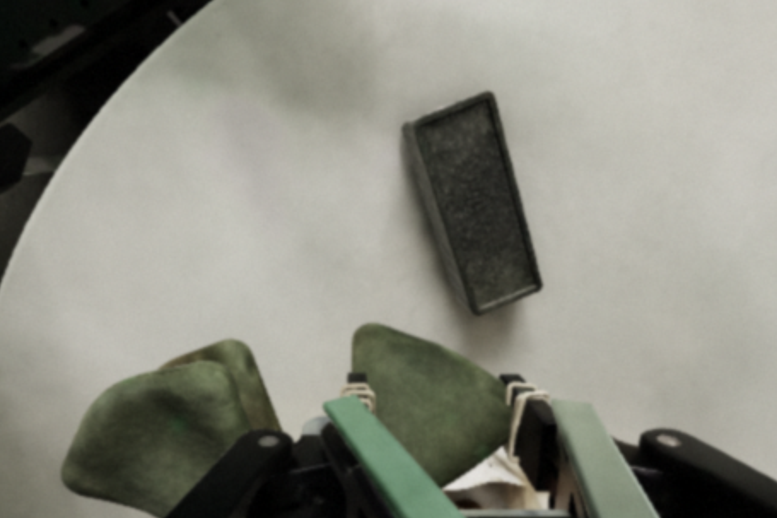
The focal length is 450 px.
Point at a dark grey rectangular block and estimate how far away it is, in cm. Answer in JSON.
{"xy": [473, 253], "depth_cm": 27.4}
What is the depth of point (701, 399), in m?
0.367
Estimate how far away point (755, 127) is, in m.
0.305
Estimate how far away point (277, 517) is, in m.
0.108
